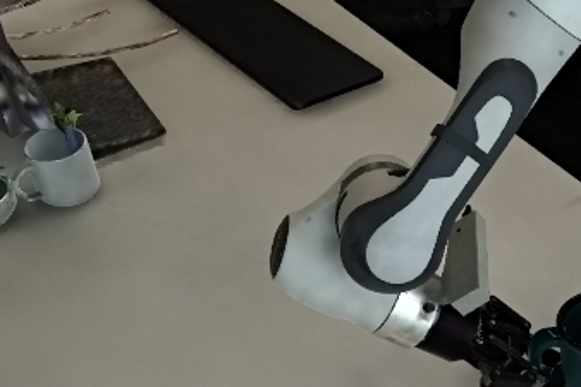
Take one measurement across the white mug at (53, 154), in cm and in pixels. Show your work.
Physical size ≈ 10.3 cm
Edge pixels: (24, 144), (95, 170)
Size in pixels = sqrt((95 - 24)^2 + (170 - 144)^2) = 76 px
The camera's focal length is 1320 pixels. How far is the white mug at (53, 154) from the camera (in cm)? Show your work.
Distance = focal length * physical size / size in pixels = 1320 * 10.3 / 76 = 178.9 cm
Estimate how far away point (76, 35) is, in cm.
219.5
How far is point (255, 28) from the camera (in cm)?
214.9
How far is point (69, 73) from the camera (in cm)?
207.3
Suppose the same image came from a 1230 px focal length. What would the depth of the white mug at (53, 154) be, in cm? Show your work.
Distance = focal length * physical size / size in pixels = 1230 * 10.3 / 76 = 166.7 cm
